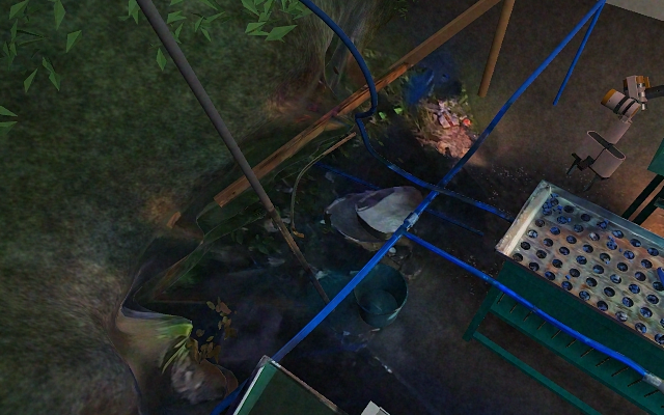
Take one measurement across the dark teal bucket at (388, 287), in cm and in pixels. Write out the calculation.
Physical size ≈ 30.7 cm
Opposite edges: (361, 318), (401, 274)
Size in pixels = √((401 - 361)² + (318 - 274)²) = 59 px
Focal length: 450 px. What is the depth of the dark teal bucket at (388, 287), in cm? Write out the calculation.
Distance from the camera = focal length × physical size / size in pixels = 450 × 30.7 / 59 = 234.2 cm
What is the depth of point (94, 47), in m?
1.30
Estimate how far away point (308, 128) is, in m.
1.68
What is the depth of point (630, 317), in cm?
138.9
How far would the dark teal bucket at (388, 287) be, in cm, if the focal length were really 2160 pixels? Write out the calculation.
Distance from the camera = focal length × physical size / size in pixels = 2160 × 30.7 / 59 = 1123.9 cm
